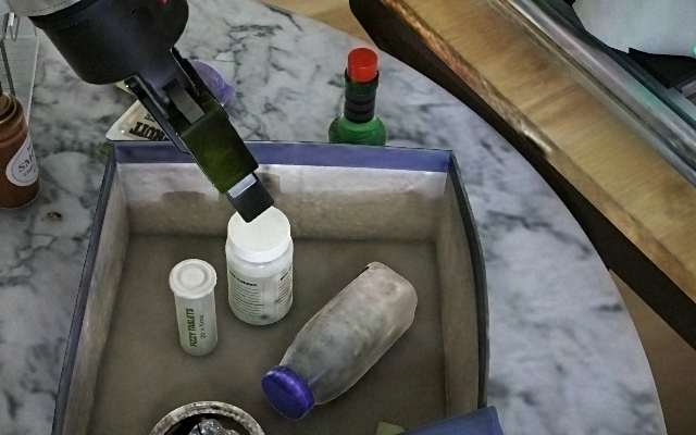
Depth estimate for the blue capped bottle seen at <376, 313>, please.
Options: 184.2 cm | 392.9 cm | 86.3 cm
86.3 cm
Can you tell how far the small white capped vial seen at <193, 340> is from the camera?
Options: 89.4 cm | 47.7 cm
89.4 cm
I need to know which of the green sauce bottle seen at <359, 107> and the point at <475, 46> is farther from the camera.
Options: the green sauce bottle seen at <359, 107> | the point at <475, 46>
the point at <475, 46>
